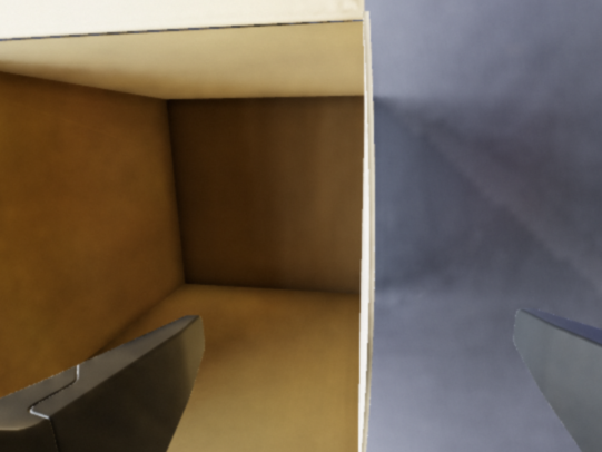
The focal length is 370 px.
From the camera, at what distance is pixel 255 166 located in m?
0.258

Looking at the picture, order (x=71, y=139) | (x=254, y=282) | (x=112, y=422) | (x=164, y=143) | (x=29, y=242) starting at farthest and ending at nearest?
(x=254, y=282) > (x=164, y=143) > (x=71, y=139) > (x=29, y=242) > (x=112, y=422)

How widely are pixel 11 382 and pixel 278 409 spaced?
110 mm

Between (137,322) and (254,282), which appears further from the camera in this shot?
(254,282)

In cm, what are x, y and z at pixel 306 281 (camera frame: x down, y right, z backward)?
(4.0, 0.4, -27.0)

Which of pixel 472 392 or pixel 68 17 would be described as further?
pixel 472 392

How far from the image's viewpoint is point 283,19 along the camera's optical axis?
0.293 ft

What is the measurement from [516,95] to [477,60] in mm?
31

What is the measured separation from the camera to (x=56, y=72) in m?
0.154

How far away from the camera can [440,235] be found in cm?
24.7

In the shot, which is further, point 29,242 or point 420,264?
point 420,264

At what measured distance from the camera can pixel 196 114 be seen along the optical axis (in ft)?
0.846

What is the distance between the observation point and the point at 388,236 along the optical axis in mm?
254

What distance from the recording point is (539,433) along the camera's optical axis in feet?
0.871

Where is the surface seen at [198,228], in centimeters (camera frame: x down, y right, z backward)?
(0.2, -7.5, -27.8)

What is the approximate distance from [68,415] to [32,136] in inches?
5.88

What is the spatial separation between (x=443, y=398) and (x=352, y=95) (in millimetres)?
228

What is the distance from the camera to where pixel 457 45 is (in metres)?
0.220

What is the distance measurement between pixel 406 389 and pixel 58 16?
0.290 meters

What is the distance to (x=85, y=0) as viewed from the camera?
0.316 feet

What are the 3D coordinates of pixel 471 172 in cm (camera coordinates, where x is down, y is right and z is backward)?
(-3.4, 10.9, -23.4)

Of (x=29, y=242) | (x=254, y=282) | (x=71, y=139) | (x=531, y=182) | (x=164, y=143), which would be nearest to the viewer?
(x=29, y=242)

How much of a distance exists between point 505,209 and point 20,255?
26.1 centimetres
